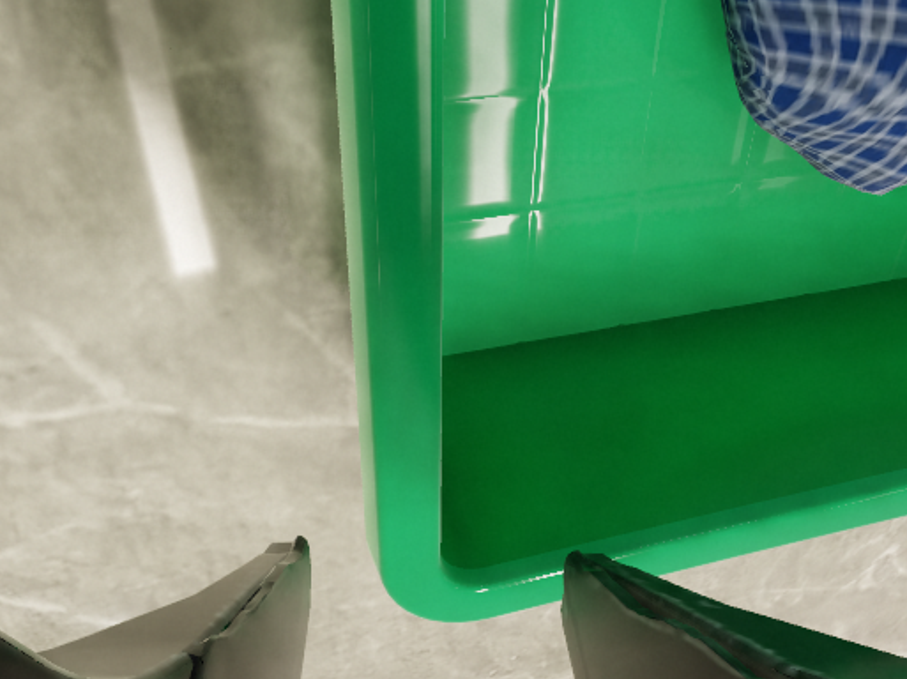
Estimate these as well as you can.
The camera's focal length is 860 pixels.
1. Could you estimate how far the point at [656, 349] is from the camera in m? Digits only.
0.205
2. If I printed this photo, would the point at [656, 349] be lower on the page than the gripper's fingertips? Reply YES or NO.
NO
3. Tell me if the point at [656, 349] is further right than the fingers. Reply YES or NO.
YES
